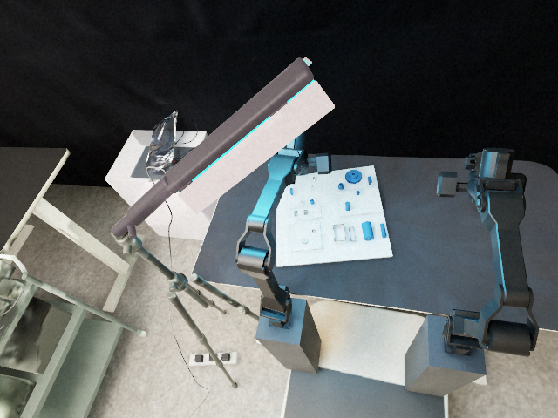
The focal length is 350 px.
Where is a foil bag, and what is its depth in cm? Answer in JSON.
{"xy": [160, 132], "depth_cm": 187.2}
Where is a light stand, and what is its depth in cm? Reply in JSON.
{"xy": [285, 108], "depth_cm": 61.8}
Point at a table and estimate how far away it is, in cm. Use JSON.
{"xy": [30, 171], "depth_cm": 168.2}
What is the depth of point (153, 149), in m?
1.87
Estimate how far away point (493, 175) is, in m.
0.73
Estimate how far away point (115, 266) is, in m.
2.20
